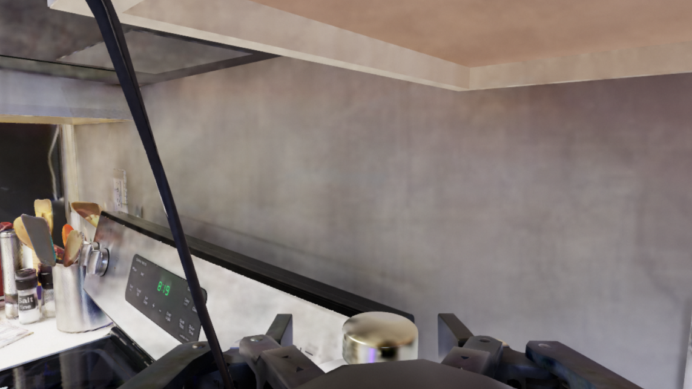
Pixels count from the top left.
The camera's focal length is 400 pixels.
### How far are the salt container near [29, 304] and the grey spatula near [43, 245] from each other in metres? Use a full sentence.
The grey spatula near [43, 245] lies at a distance from the salt container near [29, 304] of about 0.219m.

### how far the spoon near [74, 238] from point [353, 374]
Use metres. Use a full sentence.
The segment joining the spoon near [74, 238] and point [353, 374] has a length of 0.935m.

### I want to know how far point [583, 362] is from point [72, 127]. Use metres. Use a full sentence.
The direct distance between point [583, 362] and point [72, 127] works out to 1.480m.

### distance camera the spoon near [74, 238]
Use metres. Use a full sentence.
The spoon near [74, 238] lies at roughly 0.816m from the camera.

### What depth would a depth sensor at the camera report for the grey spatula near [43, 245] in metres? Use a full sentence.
The camera is separated from the grey spatula near [43, 245] by 0.816m.

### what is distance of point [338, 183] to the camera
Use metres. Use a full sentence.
Point [338, 183] appears at a camera distance of 0.490m.

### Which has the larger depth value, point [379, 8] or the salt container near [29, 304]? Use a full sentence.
Between point [379, 8] and the salt container near [29, 304], the one lying at greater depth is the salt container near [29, 304].

